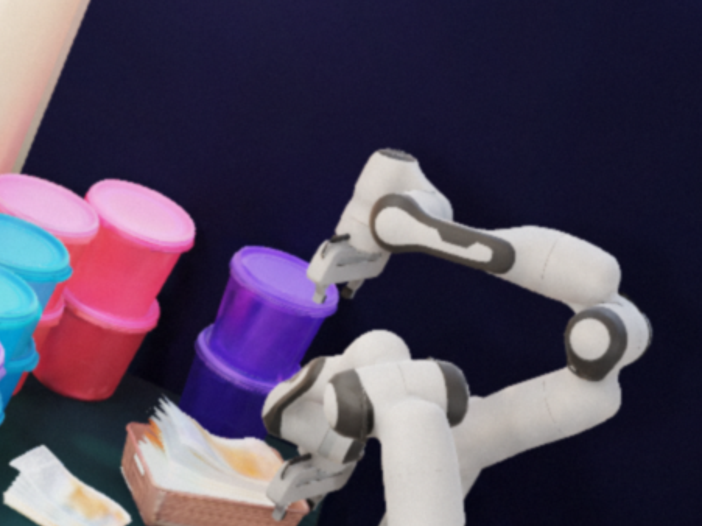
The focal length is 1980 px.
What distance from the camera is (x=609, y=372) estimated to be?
3.239m

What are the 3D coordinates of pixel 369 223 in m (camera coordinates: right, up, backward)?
(0.032, 0.067, -3.356)

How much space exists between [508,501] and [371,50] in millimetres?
936

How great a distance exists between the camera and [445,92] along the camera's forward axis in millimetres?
3651

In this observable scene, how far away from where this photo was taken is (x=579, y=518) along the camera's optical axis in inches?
152.94

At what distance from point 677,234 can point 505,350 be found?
0.401m

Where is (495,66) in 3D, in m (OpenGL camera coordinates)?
(0.265, 0.361, -3.625)

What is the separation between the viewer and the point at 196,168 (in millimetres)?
3762

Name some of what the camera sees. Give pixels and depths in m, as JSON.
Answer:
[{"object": "stained white sheet", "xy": [58, 483], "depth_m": 3.307}, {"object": "pink tub", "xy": [105, 265], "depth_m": 3.604}, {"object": "pink plastic basket", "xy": [209, 514], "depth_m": 3.424}]

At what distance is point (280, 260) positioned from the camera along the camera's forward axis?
12.295 feet

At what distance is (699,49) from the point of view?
3567 mm

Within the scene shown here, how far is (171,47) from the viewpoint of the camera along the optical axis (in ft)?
12.122

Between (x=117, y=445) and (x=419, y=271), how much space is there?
656 mm

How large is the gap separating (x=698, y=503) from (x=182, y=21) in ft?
4.446

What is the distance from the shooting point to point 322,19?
3641 millimetres
